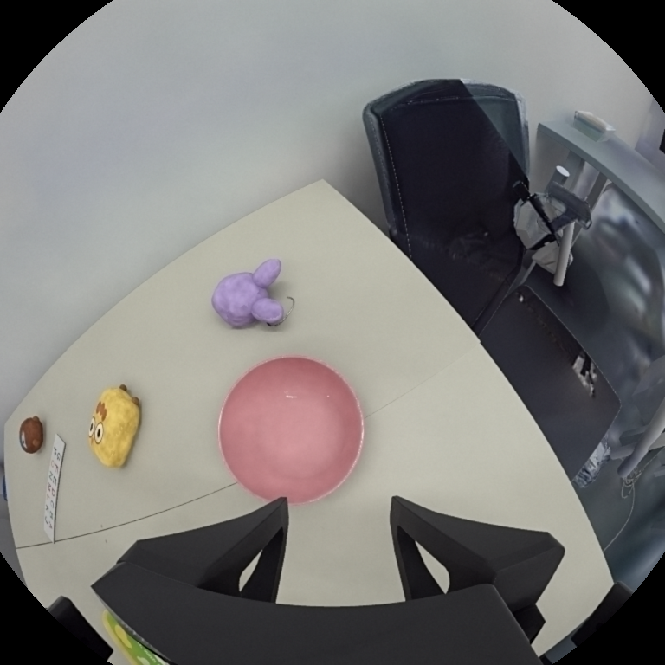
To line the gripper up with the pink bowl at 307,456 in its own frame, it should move 2.7 cm to the left and 4.4 cm down.
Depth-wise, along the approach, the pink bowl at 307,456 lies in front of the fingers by 14.8 cm.
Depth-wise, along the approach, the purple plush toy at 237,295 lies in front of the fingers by 19.9 cm.
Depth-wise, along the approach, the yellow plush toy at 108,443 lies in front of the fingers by 14.8 cm.
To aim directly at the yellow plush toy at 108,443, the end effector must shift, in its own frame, down.
